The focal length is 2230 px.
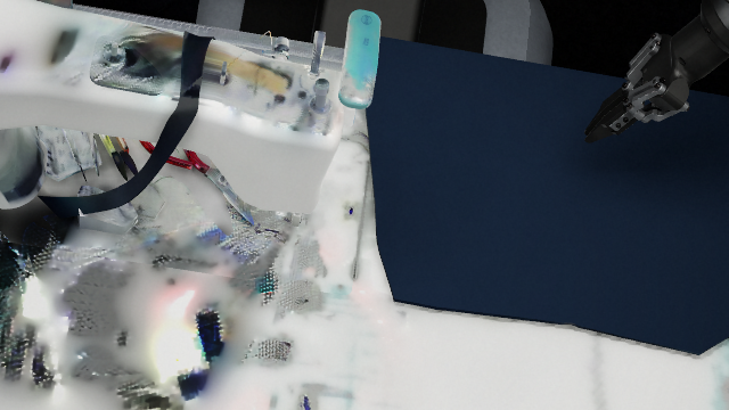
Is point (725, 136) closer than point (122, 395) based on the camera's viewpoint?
No

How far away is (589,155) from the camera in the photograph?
2.26 m

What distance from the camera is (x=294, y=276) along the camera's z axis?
2159mm

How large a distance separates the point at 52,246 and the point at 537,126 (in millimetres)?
507

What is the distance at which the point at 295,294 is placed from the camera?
7.053 ft

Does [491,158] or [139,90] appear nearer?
[139,90]

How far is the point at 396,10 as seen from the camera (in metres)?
2.73

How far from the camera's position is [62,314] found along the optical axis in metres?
2.11

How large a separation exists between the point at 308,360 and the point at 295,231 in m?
0.14

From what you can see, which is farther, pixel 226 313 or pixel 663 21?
pixel 663 21

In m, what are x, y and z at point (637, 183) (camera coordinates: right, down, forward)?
(0.276, -0.021, 2.252)

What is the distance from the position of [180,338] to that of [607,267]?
0.43m

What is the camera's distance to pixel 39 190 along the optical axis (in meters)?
2.17

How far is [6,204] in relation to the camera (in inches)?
84.79

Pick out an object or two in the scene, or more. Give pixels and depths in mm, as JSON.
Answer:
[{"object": "black strap", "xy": [190, 97], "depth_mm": 1989}]

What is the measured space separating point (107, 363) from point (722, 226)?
0.63m

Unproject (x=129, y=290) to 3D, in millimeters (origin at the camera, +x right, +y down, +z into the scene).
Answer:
(-225, 82, 2129)

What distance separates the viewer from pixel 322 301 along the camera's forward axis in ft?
7.05
